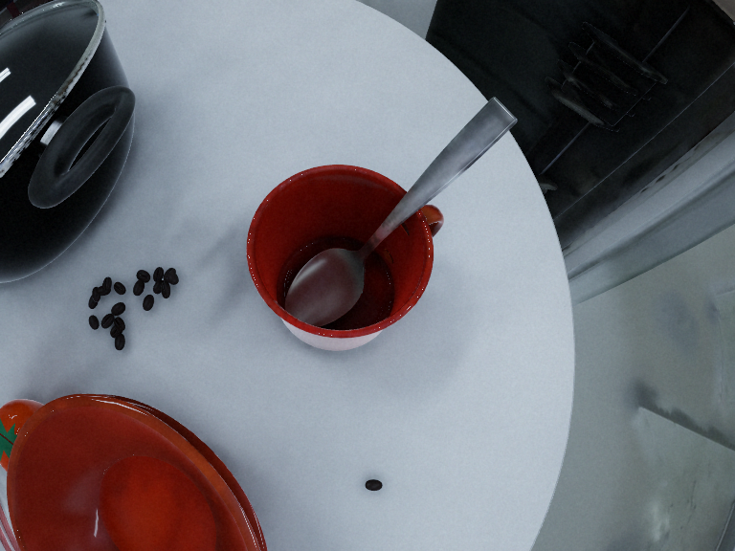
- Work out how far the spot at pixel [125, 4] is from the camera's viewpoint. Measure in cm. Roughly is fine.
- 33 cm
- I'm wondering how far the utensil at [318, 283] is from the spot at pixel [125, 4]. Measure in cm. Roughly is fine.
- 50 cm
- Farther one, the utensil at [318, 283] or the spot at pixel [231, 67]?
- The spot at pixel [231, 67]
